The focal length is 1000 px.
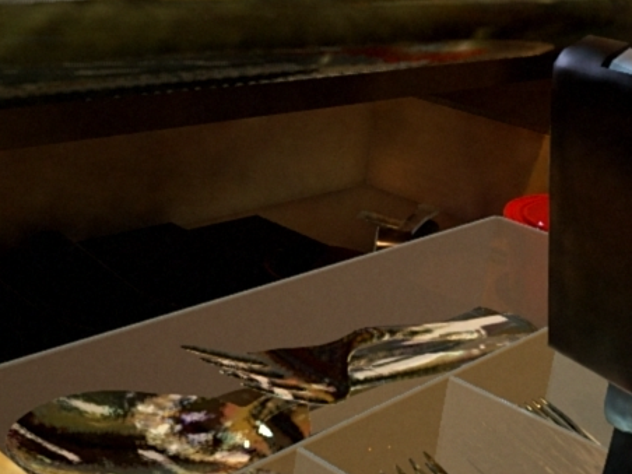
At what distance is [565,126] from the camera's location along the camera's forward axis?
15.4 centimetres

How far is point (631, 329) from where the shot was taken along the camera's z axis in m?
0.160

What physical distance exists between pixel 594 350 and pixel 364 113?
0.503 m

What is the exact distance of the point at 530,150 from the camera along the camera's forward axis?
590mm

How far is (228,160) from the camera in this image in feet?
1.928

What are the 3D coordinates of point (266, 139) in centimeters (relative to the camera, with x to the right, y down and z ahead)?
(-2.9, -5.8, 60.5)

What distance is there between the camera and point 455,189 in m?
0.634

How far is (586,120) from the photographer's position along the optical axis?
0.150 meters

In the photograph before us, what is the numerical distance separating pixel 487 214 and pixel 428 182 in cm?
4.9

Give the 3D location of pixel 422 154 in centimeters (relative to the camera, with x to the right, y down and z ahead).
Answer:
(6.9, -5.3, 64.7)

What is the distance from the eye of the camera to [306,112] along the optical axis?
0.623 metres

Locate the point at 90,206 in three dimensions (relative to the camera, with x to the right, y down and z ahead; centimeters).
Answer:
(-11.7, -1.6, 52.7)

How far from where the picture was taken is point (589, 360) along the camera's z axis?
0.561 feet

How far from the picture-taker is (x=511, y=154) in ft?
1.969
